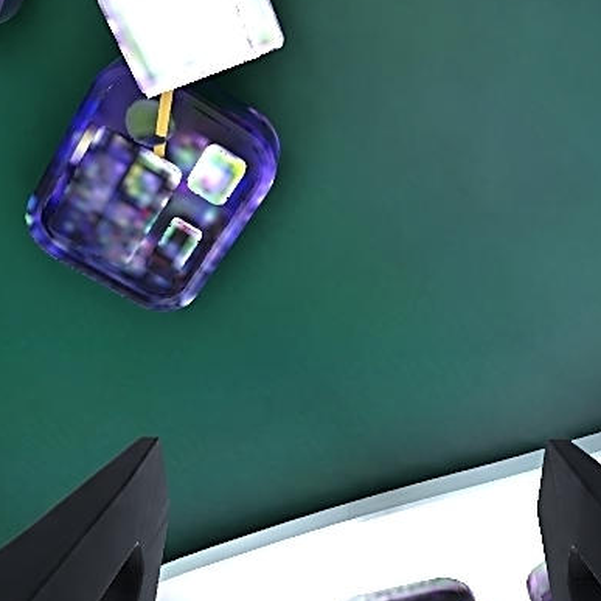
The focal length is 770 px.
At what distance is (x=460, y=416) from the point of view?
197 mm

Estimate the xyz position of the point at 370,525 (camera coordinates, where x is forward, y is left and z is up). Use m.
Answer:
(0.204, -0.018, -0.057)

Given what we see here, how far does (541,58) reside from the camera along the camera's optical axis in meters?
0.150

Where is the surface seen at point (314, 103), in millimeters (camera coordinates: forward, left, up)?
(158, -3, 41)

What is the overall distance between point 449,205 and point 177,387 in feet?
0.269

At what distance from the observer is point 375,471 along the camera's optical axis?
0.207 meters

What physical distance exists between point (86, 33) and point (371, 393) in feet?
0.350

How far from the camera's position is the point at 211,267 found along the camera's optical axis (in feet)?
0.542

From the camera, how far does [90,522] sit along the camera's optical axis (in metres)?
0.085

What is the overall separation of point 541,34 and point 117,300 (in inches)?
4.39

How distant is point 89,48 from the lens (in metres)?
0.155

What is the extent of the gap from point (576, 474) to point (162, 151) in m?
0.099

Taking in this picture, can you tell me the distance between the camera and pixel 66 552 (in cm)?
7.9

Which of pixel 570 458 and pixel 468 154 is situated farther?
pixel 468 154

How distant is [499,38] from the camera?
0.487 feet

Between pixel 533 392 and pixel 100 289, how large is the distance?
10.8 centimetres

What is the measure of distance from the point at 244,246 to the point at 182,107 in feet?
0.123

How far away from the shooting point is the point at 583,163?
160 millimetres

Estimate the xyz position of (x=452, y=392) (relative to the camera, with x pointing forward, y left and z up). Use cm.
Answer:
(19.3, -3.8, -2.2)
